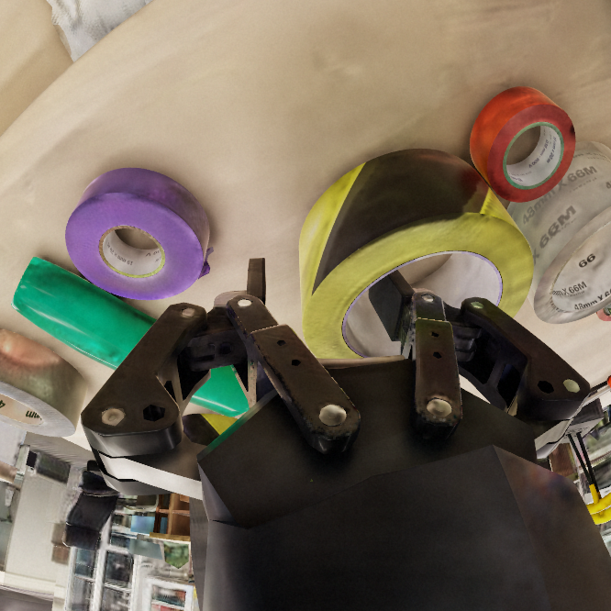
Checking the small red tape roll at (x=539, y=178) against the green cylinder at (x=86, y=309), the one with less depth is the small red tape roll.
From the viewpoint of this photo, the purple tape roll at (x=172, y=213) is 15 centimetres away.
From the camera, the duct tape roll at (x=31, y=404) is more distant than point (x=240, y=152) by 10 centimetres.
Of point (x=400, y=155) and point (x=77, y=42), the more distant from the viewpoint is point (x=77, y=42).
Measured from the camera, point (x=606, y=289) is 18 centimetres away.
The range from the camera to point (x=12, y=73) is 20 centimetres.
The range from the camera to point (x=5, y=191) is 15 centimetres.
